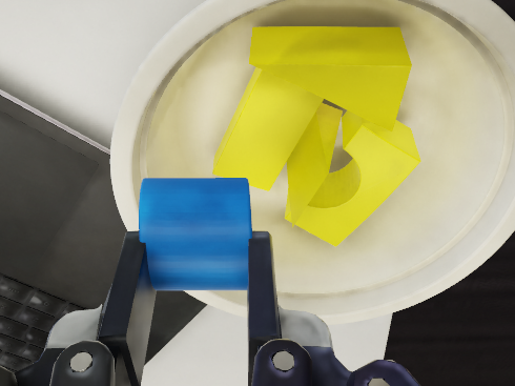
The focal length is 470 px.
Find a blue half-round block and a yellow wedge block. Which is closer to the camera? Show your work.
Blue half-round block: at (186, 234), depth ≈ 12.8 cm
Yellow wedge block: at (365, 83), depth ≈ 17.4 cm
Compare the depths: 12.8 < 17.4
Closer to the camera: blue half-round block
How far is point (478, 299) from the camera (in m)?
1.43
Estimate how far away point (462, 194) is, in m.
0.20
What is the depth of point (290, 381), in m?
0.09
